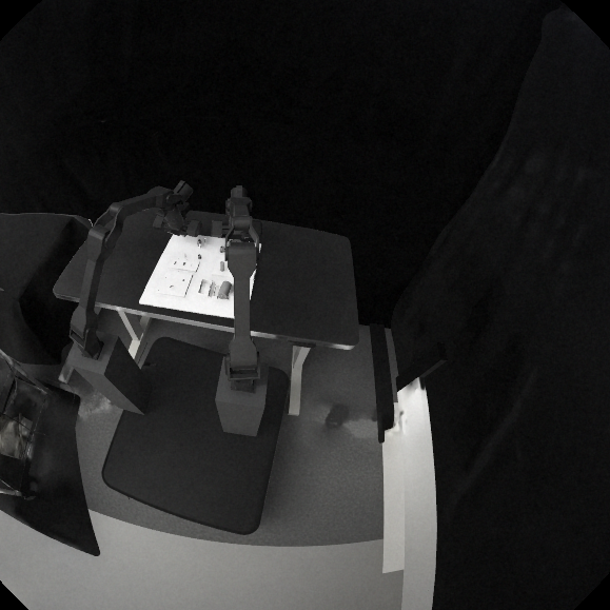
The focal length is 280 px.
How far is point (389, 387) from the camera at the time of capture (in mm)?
1721

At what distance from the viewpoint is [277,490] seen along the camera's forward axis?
122.0 cm

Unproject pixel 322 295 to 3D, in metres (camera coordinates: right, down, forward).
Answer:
(0.066, -0.035, 1.030)

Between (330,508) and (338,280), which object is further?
(330,508)

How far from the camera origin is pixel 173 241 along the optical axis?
1.034 m

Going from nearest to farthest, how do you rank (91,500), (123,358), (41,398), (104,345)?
(104,345)
(123,358)
(91,500)
(41,398)

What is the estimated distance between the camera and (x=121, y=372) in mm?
784

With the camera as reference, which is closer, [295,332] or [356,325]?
[295,332]

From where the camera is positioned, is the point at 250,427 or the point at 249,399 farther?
the point at 250,427

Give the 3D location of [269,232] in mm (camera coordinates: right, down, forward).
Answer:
(-157, -320, 1192)

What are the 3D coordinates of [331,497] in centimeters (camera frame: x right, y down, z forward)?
(14.5, 103.2, 124.2)

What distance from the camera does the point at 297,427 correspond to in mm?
1462

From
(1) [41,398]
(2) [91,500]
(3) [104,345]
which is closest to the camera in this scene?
(3) [104,345]

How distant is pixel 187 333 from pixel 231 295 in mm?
912

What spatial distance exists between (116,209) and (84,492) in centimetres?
146.3

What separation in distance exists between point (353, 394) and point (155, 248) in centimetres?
137.0

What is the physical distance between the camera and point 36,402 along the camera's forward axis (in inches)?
39.76

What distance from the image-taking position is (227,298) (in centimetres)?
92.2

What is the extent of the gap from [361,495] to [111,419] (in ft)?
4.829

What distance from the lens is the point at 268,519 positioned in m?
1.109

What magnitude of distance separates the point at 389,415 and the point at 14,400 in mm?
2384

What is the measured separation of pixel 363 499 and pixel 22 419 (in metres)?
1.965

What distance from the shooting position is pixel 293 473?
1.294 meters
